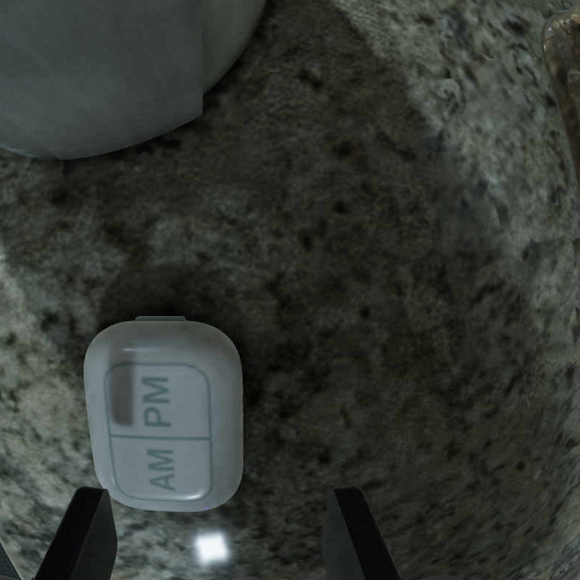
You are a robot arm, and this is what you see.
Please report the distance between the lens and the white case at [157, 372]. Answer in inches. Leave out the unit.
3.7
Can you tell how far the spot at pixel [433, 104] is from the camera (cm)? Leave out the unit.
12.3
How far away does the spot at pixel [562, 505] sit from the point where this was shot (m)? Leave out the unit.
0.156
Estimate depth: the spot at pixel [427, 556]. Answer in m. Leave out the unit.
0.143
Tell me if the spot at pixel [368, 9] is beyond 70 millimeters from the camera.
Yes
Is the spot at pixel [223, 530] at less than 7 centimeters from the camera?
No
